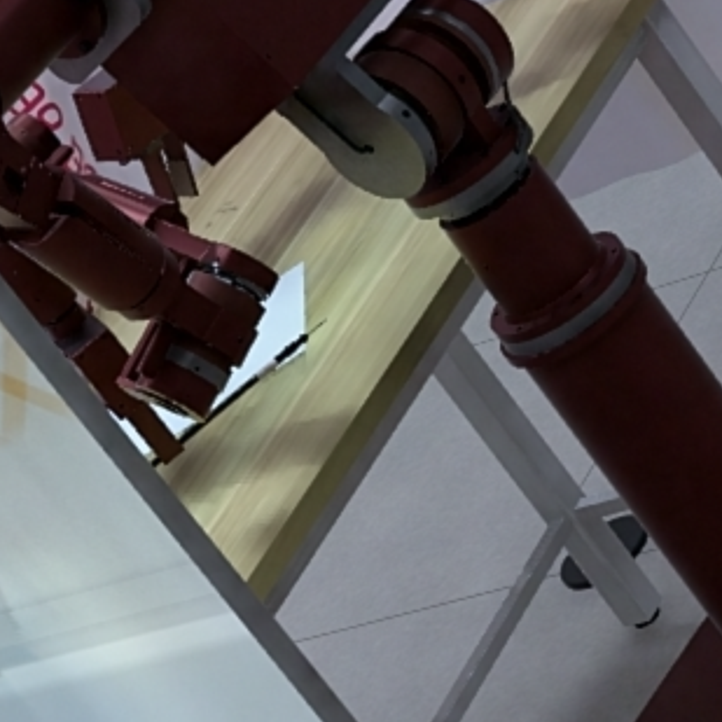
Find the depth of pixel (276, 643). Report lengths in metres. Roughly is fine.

3.2 m

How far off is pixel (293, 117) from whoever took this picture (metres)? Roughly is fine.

3.4 m

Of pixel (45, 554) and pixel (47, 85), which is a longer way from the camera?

Pixel (47, 85)

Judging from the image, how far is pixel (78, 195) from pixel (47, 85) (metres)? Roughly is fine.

0.9 m

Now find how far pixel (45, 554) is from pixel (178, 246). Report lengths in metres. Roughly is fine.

0.3 m

